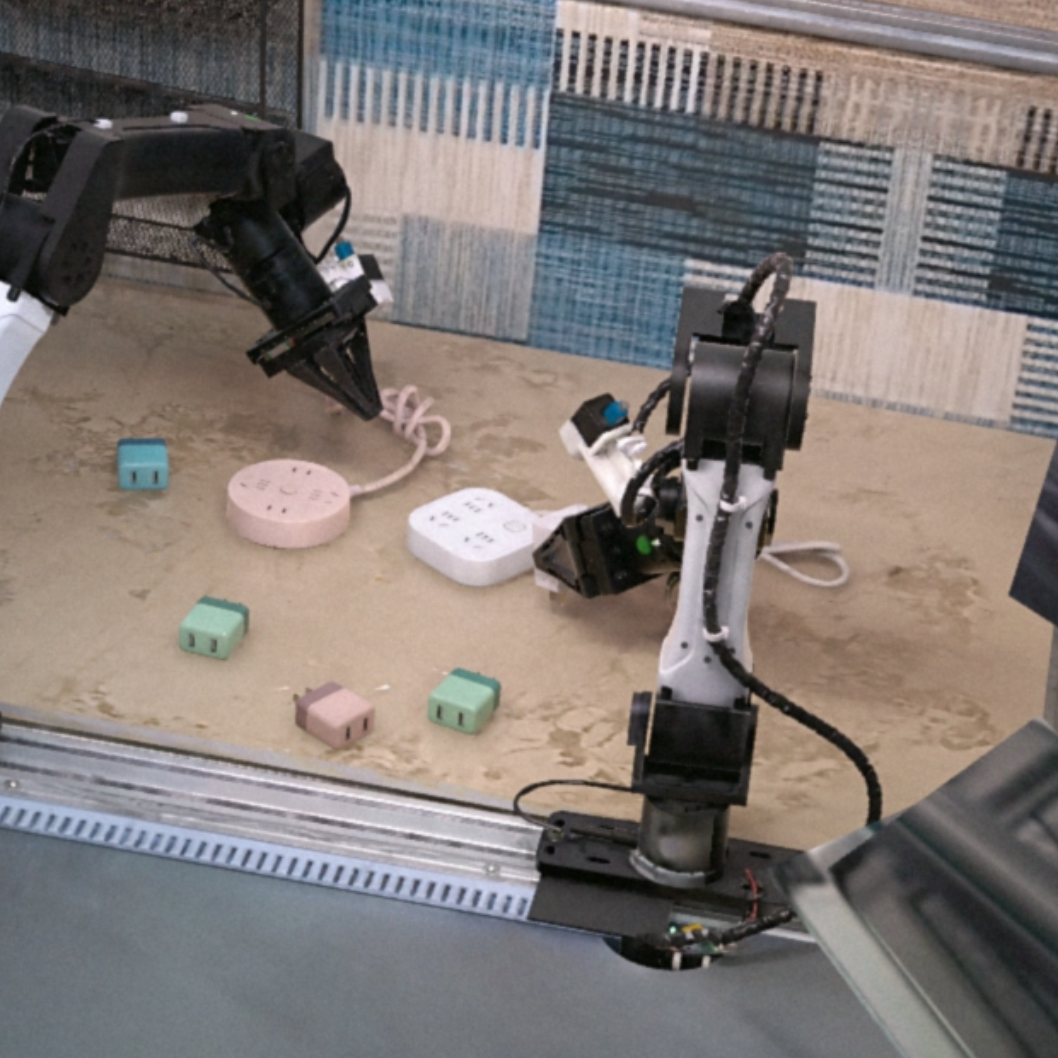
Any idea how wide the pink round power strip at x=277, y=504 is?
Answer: Around 0.10 meters
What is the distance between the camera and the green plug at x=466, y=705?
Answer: Around 2.20 meters
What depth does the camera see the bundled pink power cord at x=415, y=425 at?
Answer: Around 2.55 meters
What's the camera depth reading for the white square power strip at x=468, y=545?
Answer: Around 2.39 meters
